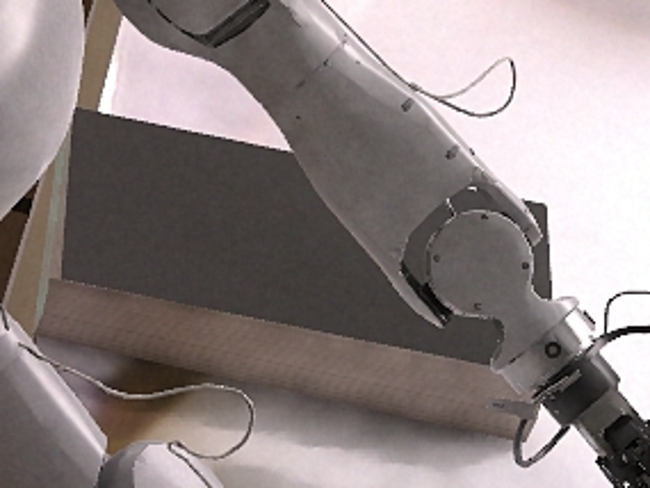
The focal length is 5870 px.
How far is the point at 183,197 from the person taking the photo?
14.746 ft

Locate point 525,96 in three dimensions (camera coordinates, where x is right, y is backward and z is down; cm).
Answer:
(16.7, -488.6, -12.2)

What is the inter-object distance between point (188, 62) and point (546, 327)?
62.7 cm

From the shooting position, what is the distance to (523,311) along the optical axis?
4.272 meters

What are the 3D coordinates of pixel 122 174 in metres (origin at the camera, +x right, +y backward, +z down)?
(-0.156, -4.501, -0.053)

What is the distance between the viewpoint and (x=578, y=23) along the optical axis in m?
5.014

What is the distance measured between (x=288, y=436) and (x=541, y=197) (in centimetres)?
47.1

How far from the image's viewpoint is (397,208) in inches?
167.57

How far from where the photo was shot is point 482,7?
499.7 cm

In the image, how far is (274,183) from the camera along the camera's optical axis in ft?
14.908

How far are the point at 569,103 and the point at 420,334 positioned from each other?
534mm

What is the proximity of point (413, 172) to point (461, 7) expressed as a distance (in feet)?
2.463

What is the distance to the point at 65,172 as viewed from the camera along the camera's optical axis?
14.749 feet

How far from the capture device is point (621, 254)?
470.7 centimetres

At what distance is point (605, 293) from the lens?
4651mm

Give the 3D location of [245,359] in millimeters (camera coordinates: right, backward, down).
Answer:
(-60, -4401, 86)
